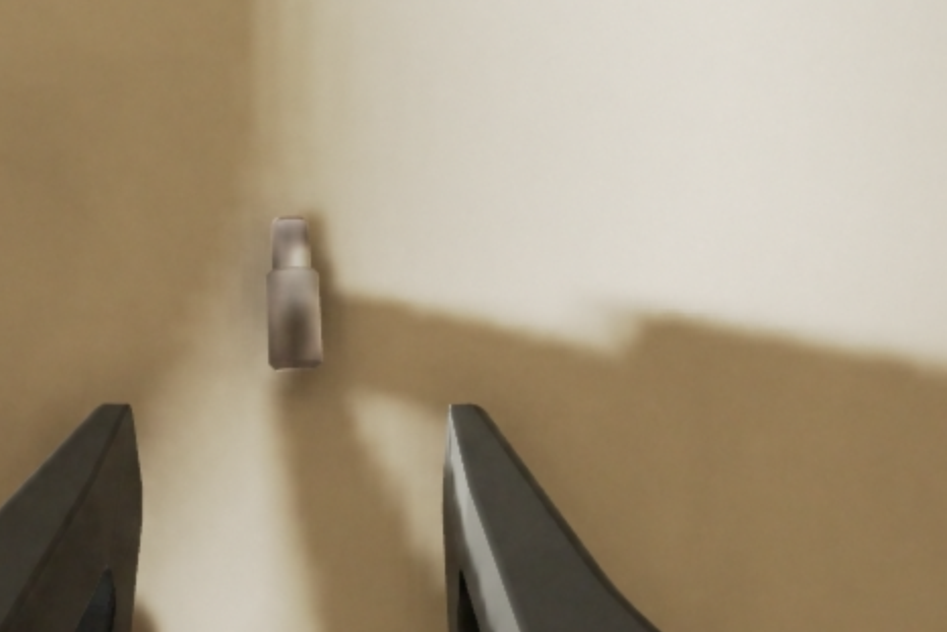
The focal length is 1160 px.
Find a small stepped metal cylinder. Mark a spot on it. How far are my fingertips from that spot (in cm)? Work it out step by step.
Where the fingertips would meet: at (291, 451), depth ≈ 11.2 cm
Small stepped metal cylinder: at (283, 305), depth ≈ 14.4 cm
Forward = object depth − fingertip depth = 14.4 − 11.2 = 3.2 cm
Right of the fingertips ≈ -0.2 cm
Down from the fingertips ≈ -1.1 cm
Distance = √(forward² + right² + down²) = √(3.2² + (-0.2)² + (-1.1)²) = 3.4 cm
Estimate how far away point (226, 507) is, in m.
0.145
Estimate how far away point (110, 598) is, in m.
0.101
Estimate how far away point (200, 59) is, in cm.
16.0
